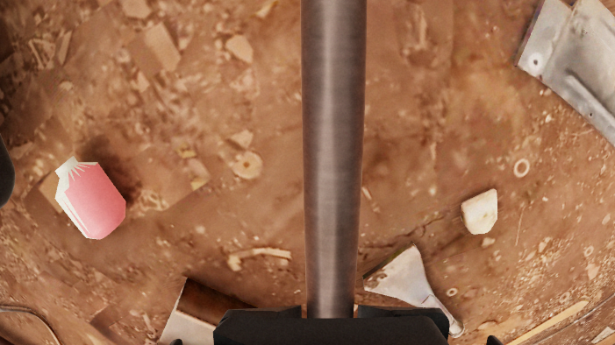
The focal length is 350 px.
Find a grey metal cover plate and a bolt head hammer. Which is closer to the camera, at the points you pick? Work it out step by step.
Grey metal cover plate: pixel (604, 59), depth: about 18.4 cm
Bolt head hammer: pixel (339, 38), depth: about 10.3 cm
Depths: 10.3 < 18.4
Answer: bolt head hammer
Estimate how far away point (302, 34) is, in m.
0.109
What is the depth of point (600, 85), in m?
0.195
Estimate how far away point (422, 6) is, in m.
0.188
